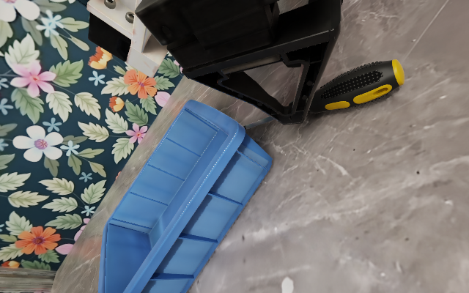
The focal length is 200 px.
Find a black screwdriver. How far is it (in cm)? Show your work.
Pixel: (366, 85)
Endpoints: (347, 71), (361, 105)
Size in the image = √((361 - 347)² + (105 - 71)²) = 37 px
Real size ≈ 2.7 cm
Depth = focal length · real size / size in the image = 200 · 2.7 / 37 = 14.6 cm
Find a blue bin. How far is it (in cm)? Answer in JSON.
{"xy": [188, 169], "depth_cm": 28.0}
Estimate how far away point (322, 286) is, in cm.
12.2
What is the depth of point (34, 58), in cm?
43.7
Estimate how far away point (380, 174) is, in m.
0.13
